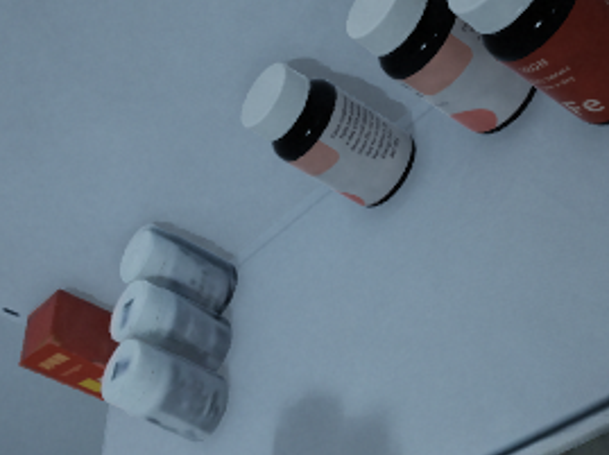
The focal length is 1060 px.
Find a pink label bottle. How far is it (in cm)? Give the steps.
Location: (340, 134)
Edge pixels: (324, 185), (371, 106)
Span in pixels = √((371 − 324)² + (185 − 106)²) = 92 px
Physical span ≈ 5.9 cm
Depth = focal length × physical span ÷ span in pixels = 1060 × 5.9 ÷ 92 = 68.0 cm
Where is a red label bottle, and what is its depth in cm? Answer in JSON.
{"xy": [562, 35], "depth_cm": 51.4}
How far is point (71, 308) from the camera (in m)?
0.906
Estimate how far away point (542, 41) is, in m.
0.516
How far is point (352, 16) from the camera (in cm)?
61.9
